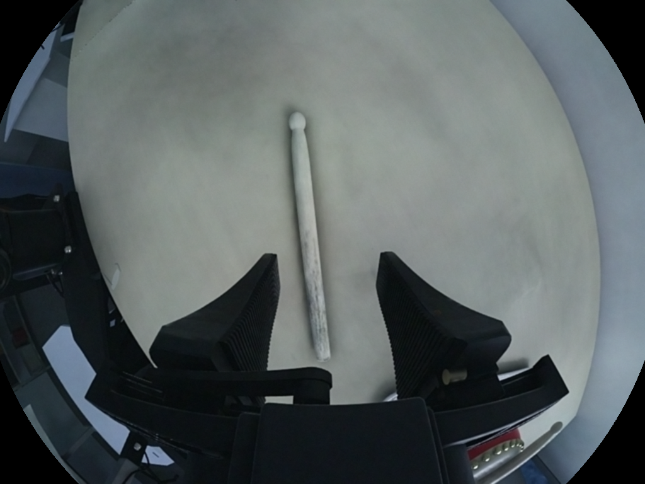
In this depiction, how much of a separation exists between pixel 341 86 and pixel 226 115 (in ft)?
0.374

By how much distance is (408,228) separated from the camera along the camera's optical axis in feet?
0.674

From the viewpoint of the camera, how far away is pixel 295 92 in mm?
192

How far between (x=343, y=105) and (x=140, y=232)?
0.807 feet

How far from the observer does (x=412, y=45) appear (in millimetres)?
185

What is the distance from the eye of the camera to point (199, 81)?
188 millimetres

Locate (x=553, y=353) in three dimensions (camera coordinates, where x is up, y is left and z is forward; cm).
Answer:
(-18.8, -38.8, 22.8)

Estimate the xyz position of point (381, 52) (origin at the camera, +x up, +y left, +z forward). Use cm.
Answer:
(19.8, -6.2, 18.7)

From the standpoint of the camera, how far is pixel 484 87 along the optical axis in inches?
7.47

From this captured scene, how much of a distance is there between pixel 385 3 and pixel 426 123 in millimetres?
180

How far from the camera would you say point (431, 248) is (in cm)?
20.7

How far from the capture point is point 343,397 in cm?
22.3

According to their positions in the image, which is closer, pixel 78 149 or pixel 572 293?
pixel 78 149

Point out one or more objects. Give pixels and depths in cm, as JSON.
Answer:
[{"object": "wooden drumstick", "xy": [307, 193], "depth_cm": 18.8}]

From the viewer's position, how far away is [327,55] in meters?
0.187

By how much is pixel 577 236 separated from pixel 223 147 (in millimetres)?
490

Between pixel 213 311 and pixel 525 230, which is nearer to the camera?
pixel 213 311
